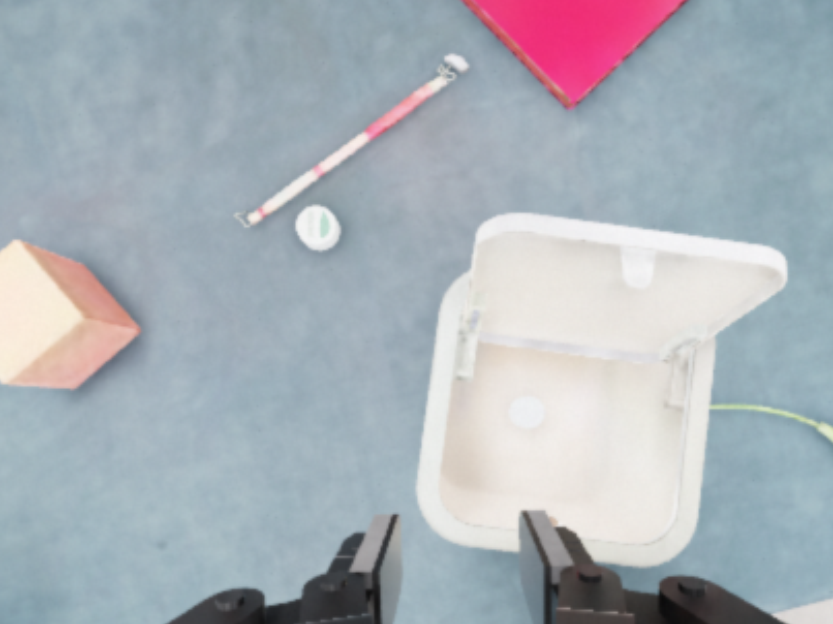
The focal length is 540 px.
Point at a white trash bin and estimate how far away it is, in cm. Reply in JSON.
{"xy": [656, 294], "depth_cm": 22.1}
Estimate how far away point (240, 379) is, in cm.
41.3
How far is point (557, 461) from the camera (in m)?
0.415
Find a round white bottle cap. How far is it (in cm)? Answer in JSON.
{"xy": [325, 226], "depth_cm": 40.6}
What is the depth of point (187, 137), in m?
0.421
